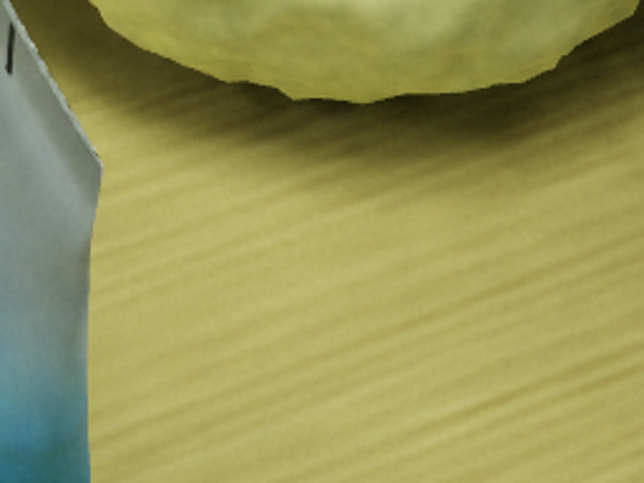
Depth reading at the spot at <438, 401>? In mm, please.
Seen from the camera, the spot at <438, 401> lies at a depth of 699 millimeters.
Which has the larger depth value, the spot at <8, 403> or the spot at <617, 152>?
Comparing the spot at <617, 152> and the spot at <8, 403>, the more distant object is the spot at <617, 152>.
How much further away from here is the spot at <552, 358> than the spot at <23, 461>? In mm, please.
Seen from the camera, the spot at <552, 358> lies further off than the spot at <23, 461> by about 125 millimeters.
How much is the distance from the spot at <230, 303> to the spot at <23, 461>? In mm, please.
Taking depth into account, the spot at <230, 303> and the spot at <23, 461> are 129 millimeters apart.
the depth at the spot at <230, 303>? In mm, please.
Looking through the camera, the spot at <230, 303> is about 709 millimeters away.
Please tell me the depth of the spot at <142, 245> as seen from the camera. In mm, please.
As far as I can tell, the spot at <142, 245> is 716 millimeters from the camera.
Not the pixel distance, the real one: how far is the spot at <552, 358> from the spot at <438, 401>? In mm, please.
The straight-line distance between the spot at <552, 358> and the spot at <438, 401> is 23 millimeters.
